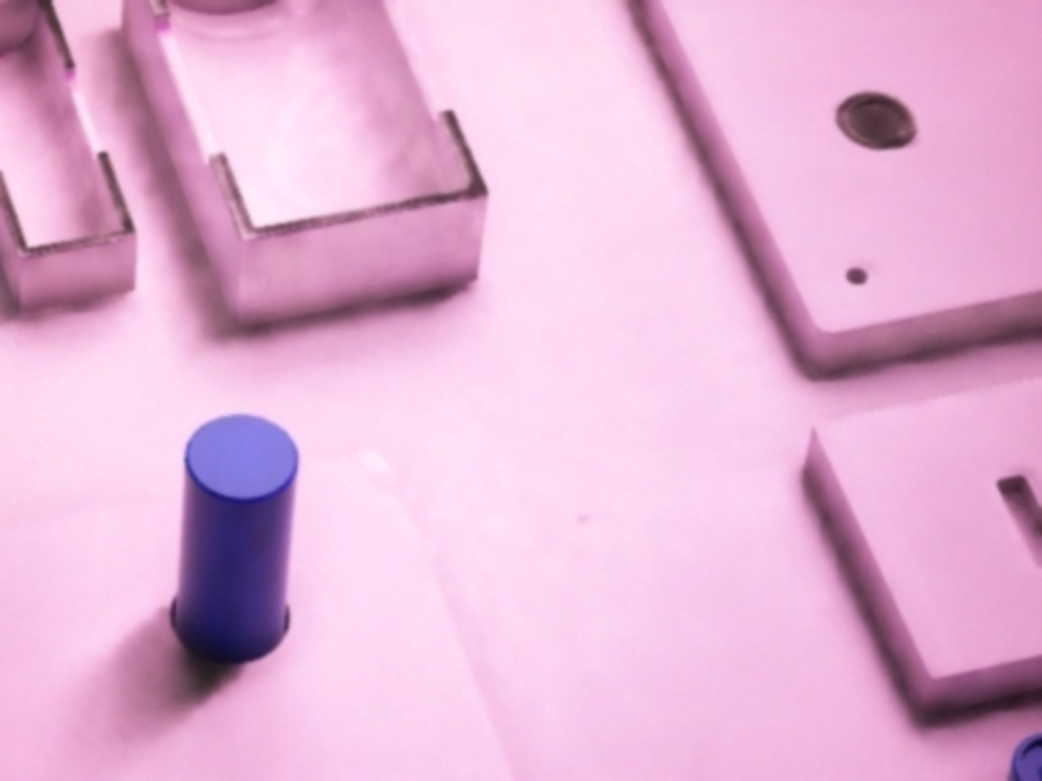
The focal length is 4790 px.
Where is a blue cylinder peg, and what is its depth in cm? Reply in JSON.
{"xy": [213, 612], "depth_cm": 67.0}
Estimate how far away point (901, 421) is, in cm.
72.0
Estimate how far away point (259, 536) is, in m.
0.657
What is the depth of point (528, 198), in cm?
75.5
